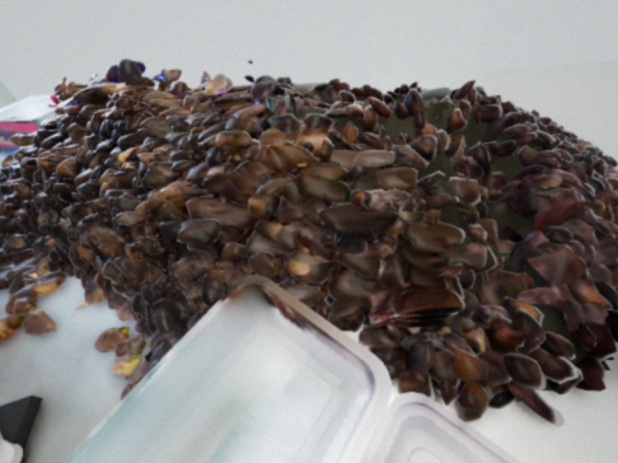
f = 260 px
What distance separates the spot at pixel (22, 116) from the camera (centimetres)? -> 76.4 cm
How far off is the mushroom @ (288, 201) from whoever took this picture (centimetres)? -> 33.9 cm
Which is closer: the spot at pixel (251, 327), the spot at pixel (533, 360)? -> The spot at pixel (251, 327)
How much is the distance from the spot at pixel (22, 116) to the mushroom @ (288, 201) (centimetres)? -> 97.2 cm
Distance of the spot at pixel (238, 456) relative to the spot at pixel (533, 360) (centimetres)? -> 28.2 cm
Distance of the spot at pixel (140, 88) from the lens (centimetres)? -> 46.0 cm
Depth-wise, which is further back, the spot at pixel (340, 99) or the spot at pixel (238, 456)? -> The spot at pixel (340, 99)
